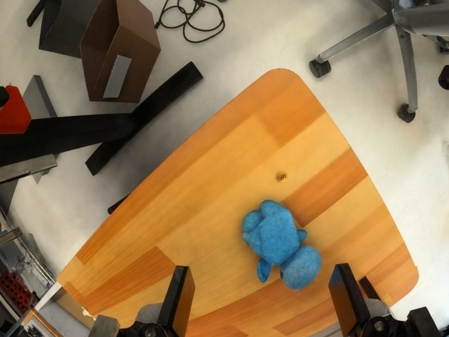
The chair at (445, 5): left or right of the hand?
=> right
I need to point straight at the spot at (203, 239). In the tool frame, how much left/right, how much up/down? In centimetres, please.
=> left by 4.5 / down by 2.0
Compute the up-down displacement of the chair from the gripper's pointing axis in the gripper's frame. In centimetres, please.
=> up by 23.8
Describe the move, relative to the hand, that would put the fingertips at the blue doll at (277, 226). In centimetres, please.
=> right by 1.1 / up by 0.5 / forward by 3.0
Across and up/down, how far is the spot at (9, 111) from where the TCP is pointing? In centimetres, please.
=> left by 30.2 / up by 9.8
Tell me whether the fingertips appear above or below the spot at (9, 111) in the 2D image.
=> below
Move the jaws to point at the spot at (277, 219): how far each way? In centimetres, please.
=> right by 1.1 / up by 0.8
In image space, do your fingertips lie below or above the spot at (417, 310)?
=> above
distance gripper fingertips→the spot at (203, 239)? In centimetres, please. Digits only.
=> 6.5
